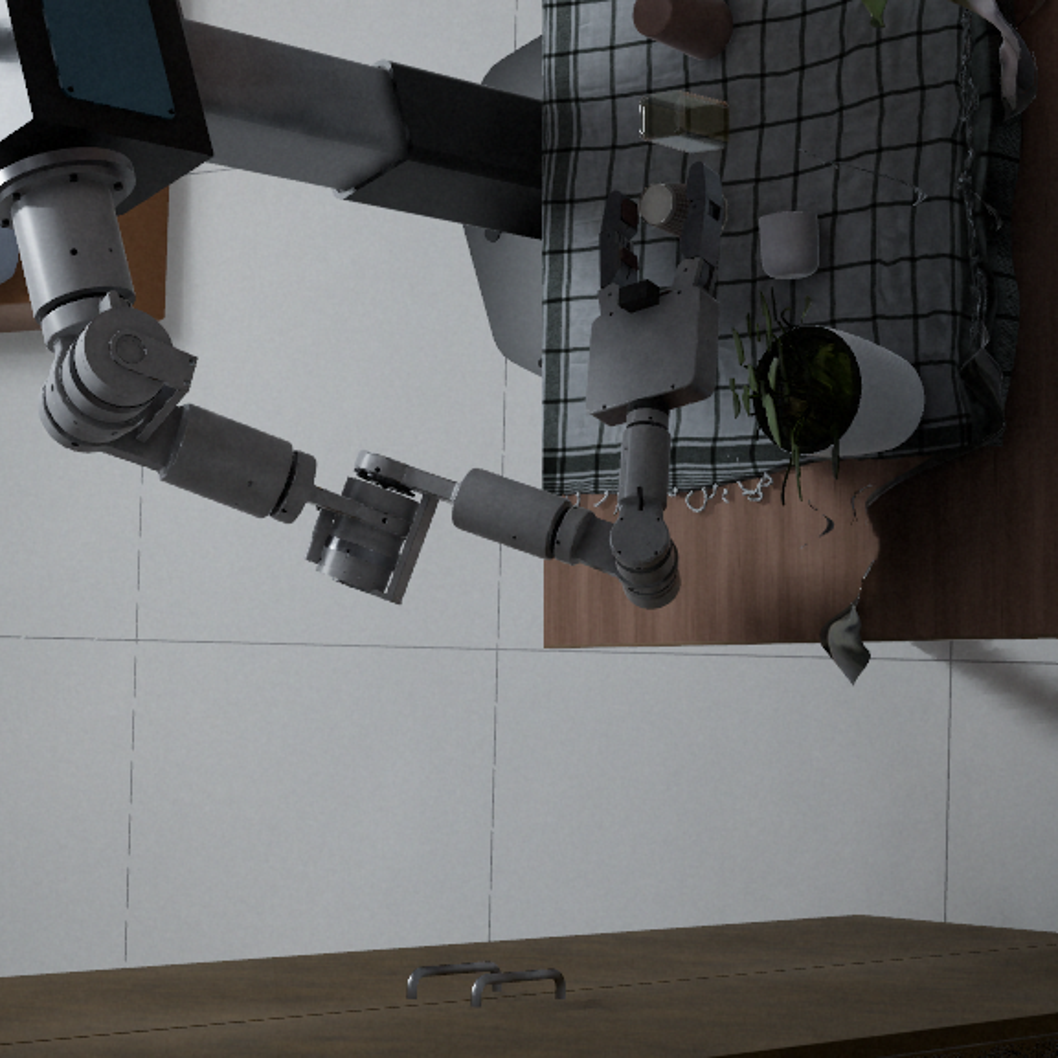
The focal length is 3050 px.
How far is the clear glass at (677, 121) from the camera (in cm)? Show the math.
True size ≈ 11.1 cm
Edges: (639, 121), (729, 121)
Size in the image = 729 - 639 = 90 px
Distance = focal length × true size / size in the image = 3050 × 11.1 / 90 = 376.2 cm
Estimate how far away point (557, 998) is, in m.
2.973
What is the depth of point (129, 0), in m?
3.495
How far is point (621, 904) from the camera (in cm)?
452.7
